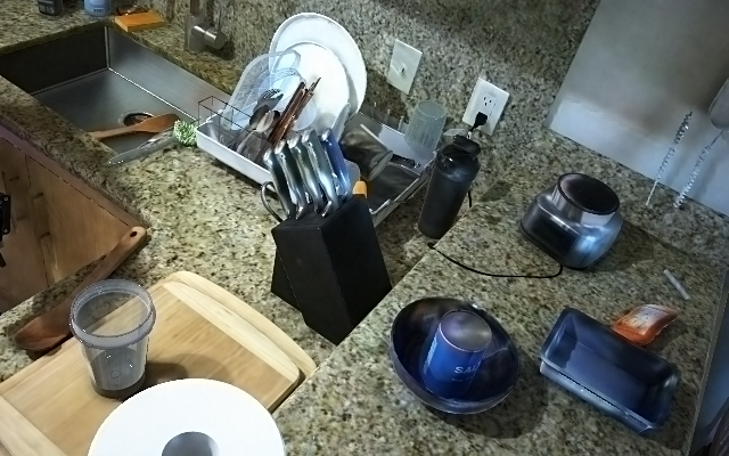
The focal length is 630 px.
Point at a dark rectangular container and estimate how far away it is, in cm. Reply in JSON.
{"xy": [629, 396], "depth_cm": 96.5}
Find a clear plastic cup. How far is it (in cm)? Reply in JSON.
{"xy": [121, 360], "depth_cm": 81.3}
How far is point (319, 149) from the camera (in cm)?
96.6
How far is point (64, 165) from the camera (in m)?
1.295
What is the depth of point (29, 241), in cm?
165.2
